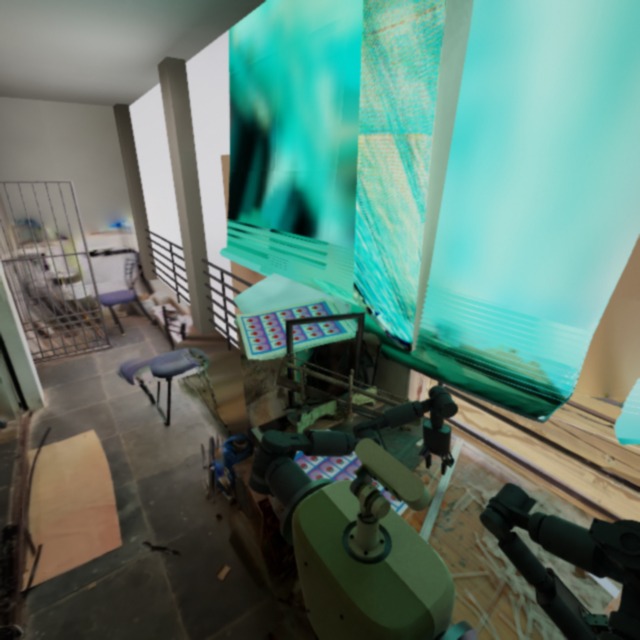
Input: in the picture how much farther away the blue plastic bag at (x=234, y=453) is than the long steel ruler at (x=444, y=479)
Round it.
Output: 3 feet
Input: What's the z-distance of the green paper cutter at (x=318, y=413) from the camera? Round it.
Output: 5 feet
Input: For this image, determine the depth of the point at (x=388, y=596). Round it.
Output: 2 feet
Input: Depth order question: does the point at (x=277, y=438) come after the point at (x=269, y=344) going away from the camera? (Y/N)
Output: N
